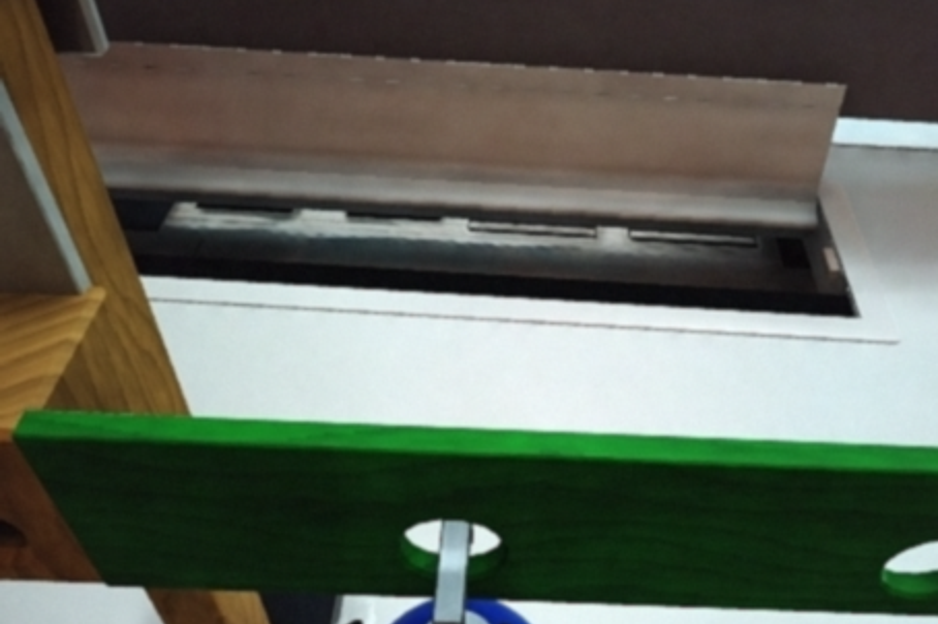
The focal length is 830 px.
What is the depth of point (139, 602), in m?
0.25
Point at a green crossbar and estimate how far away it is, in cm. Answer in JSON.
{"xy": [734, 542], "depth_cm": 10.2}
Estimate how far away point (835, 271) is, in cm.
37.5
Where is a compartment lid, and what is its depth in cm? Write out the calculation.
Position in the image: (277, 153)
Edges: (442, 216), (451, 62)
Apparent size = √((451 − 442)² + (216 − 62)²) = 154 px
True size ≈ 7.2 cm
Distance = focal length × true size ÷ apparent size = 830 × 7.2 ÷ 154 = 38.8 cm
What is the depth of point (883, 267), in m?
0.37
